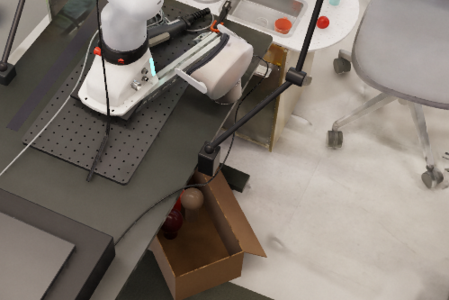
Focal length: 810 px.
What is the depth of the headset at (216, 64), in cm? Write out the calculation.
Physical size ≈ 18.3 cm
Endpoints: (194, 87), (242, 38)
Apparent size = √((242 - 194)² + (87 - 38)²) = 69 px
Distance from the camera = focal length · physical size / apparent size = 810 · 18.3 / 69 = 214.8 cm
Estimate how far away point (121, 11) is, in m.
1.842
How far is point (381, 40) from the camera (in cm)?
264.9
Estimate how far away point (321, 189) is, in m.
2.849
